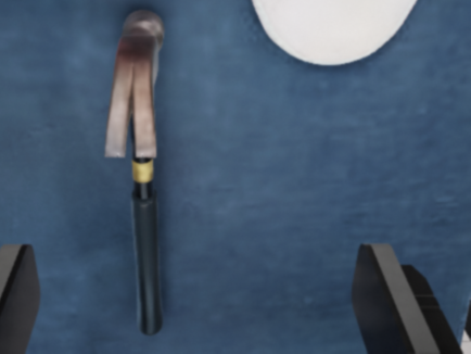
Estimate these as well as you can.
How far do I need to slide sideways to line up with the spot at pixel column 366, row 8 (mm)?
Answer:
right by 100 mm
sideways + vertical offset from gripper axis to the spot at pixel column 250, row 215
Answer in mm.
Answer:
right by 40 mm, down by 143 mm
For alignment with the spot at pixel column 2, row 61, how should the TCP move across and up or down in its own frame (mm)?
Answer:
left by 121 mm, down by 30 mm
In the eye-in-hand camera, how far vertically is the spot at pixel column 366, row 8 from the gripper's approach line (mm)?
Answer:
up by 8 mm
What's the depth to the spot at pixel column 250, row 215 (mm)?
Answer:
414 mm
